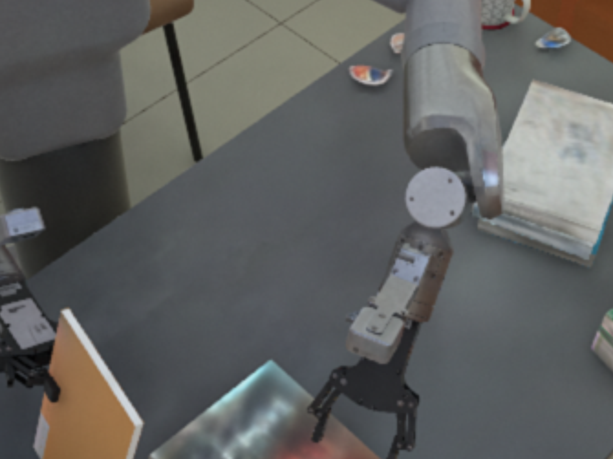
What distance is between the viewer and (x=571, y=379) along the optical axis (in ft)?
4.471

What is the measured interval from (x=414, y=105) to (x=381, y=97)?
0.504 meters

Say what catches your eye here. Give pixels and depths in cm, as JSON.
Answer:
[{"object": "white book", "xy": [540, 183], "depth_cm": 144.9}]

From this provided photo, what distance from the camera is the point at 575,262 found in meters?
1.475

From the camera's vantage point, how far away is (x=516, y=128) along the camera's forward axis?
1510 mm

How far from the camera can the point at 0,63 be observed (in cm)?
127.5

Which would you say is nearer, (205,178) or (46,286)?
(46,286)

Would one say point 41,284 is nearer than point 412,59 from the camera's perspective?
No

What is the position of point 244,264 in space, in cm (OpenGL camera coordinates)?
(-7.8, -4.4, -146.0)

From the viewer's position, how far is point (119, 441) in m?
1.070

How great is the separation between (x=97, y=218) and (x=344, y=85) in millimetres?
406

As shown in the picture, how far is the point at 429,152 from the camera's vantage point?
1.152m

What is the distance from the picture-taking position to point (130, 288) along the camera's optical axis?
1.433 metres

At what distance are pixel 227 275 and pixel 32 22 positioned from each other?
396 millimetres

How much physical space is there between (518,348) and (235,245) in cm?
38.5

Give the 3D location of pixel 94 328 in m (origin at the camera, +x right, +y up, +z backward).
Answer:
(-0.254, -0.119, -1.395)

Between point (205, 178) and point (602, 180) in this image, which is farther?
point (205, 178)

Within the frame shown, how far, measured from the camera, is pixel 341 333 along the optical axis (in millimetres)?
1397
